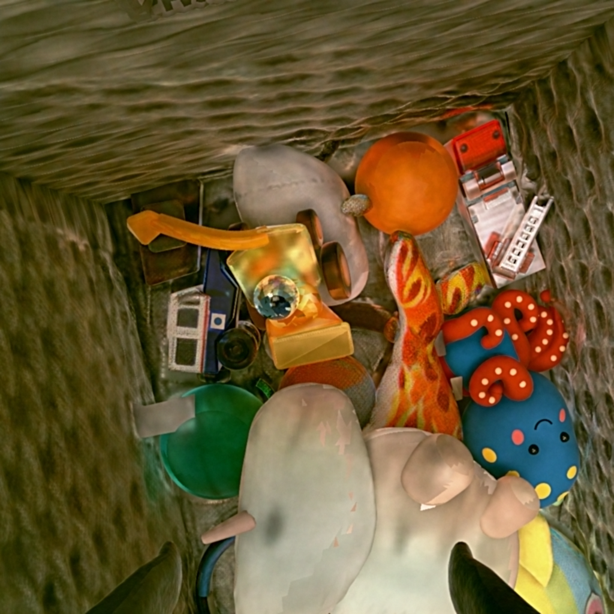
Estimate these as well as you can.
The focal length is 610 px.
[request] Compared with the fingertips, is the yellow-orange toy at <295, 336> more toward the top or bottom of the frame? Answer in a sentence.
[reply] The yellow-orange toy at <295, 336> is closer to the top edge than the fingertips.
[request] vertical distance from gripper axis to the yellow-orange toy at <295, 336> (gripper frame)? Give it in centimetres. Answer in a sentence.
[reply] In the wrist camera image, the vertical offset of the yellow-orange toy at <295, 336> from the gripper's pointing line is 4.3 cm up.
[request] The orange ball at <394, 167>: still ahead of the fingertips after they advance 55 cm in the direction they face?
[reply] no
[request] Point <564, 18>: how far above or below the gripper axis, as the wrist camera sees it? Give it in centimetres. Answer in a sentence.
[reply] The vertical component of point <564, 18>'s offset from the gripper axis, in the wrist image, is 22.1 cm up.
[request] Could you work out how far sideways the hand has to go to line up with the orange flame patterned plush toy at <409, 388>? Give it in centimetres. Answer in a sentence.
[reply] The arm's lateral step to align the jaws with the orange flame patterned plush toy at <409, 388> is 7.7 cm right.
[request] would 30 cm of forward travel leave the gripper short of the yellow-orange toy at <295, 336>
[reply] no
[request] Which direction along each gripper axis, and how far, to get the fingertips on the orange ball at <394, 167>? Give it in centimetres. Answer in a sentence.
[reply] The fingertips will meet the orange ball at <394, 167> after a gripper-frame move of 6.1 cm right, 15.6 cm up and 25.4 cm forward.
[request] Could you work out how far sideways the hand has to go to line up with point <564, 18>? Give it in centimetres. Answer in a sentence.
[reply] The lateral move that lines the hand up with point <564, 18> is 13.6 cm right.
